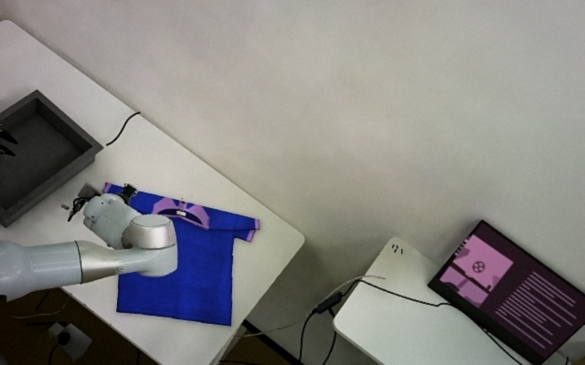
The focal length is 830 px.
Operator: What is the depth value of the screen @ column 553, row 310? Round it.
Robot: The camera is separated from the screen @ column 553, row 310 by 2.1 m.
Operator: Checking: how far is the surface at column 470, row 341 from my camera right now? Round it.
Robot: The estimated depth of the surface at column 470, row 341 from the camera is 2.2 m.
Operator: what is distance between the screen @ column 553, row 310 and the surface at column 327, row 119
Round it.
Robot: The direct distance between the screen @ column 553, row 310 and the surface at column 327, row 119 works out to 0.8 m.
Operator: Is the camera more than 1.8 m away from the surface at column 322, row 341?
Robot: Yes
